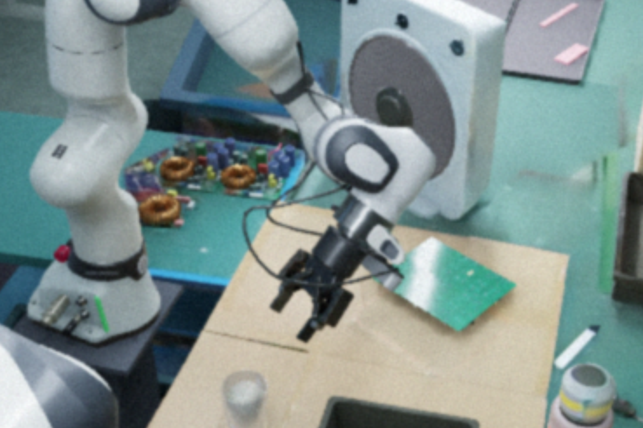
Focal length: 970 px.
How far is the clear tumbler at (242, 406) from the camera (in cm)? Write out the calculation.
Real size ≈ 6.5 cm
Endpoints: (223, 406), (266, 406)
Size in pixels = 266 − 223 = 43 px
Depth = focal length × real size / size in pixels = 970 × 6.5 / 43 = 146.6 cm
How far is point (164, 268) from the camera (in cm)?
203.1
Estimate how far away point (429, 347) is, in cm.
169.9
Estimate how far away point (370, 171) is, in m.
1.41
